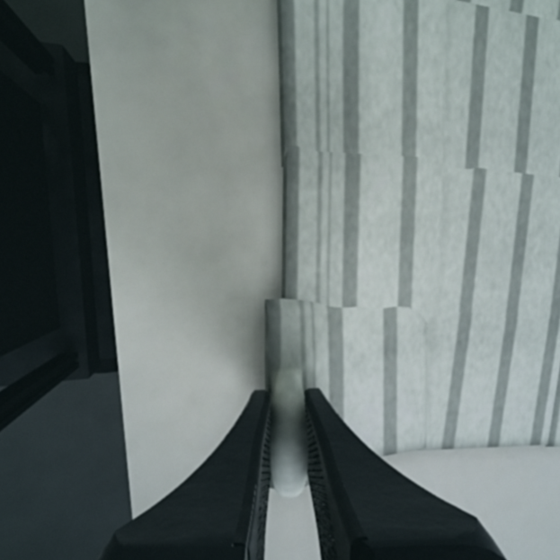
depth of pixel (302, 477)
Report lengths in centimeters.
Close to 9.9 cm.
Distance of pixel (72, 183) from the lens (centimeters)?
About 55.6 cm.
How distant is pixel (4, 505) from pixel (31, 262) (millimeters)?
Somewhere around 766 mm.
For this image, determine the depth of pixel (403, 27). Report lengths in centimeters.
Pixel (403, 27) sits about 12.5 cm away.
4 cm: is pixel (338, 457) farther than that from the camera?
Yes
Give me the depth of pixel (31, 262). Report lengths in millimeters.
The camera is 491 mm from pixel (31, 262).
